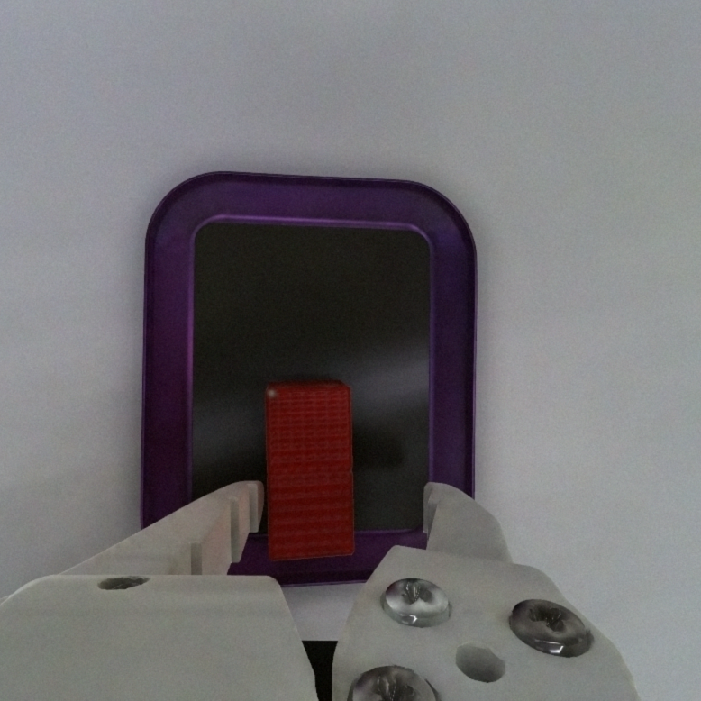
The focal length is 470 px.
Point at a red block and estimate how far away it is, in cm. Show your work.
Pixel: (311, 458)
Edges: (307, 381), (311, 557)
Size in the image = √((311 − 307)² + (557 − 381)²) = 176 px
Actual size ≈ 4.1 cm
Distance from the camera = focal length × actual size / size in the image = 470 × 4.1 / 176 = 10.9 cm
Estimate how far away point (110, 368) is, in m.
0.126
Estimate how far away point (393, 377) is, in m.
0.133
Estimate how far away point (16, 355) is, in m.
0.123
